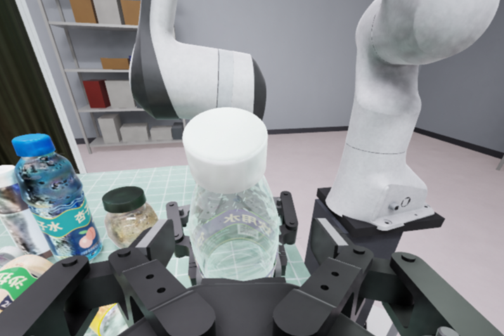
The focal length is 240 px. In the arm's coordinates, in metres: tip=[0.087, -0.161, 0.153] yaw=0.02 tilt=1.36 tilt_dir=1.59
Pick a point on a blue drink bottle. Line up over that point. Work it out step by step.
Blue drink bottle: pixel (71, 221)
Spot straight below the gripper: (243, 305)
Offset right in the picture ≈ -0.254 m
Offset up in the picture ≈ 0.172 m
Picture right, in the arm's axes = (cos(yaw), sin(yaw)) = (cos(0.02), sin(0.02)) = (1.000, 0.020)
Picture up, in the arm's axes = (-sin(yaw), cos(yaw)) = (-0.020, 1.000)
Move = offset right × picture right + offset up × picture up = -0.254 × (1.000, 0.020) + 0.172 × (-0.020, 1.000) = (-0.257, 0.167) m
Goal = tip + move = (0.087, -0.161) + (-0.257, 0.167) = (-0.170, 0.006) m
Distance to move = √((-0.257)² + 0.167²) = 0.306 m
Lined up before the move (within 0.02 m)? 0.306 ≥ 0.02, so no
